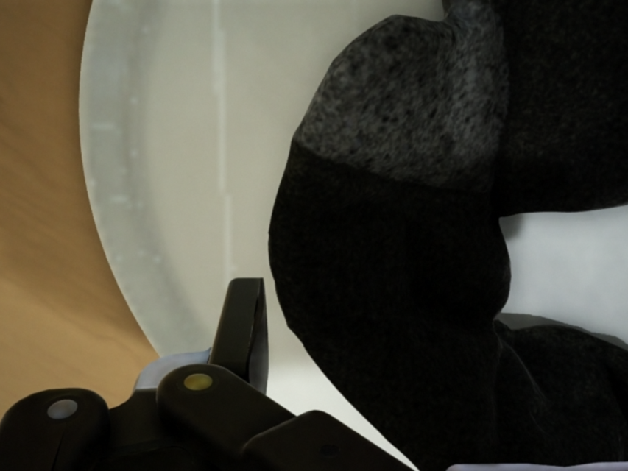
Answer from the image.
which is nearer, the point at 512,453 or the point at 187,289
Return JSON. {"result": "point at 512,453"}
In terms of distance from the camera, does the point at 201,200 exceed the point at 504,135? Return JSON. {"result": true}
Could you tell me how far apart the point at 504,135 and the point at 156,245 really are in mm? Return JSON. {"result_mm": 124}
Which is the far one, the point at 524,401 or the point at 156,245? Return JSON. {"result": "point at 156,245"}
Can you tell how far the point at 435,249 is from the camera in mm? Return JSON. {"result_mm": 185}
Between the point at 435,249 and the point at 512,453, what's the distance in mm? Return JSON. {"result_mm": 53}
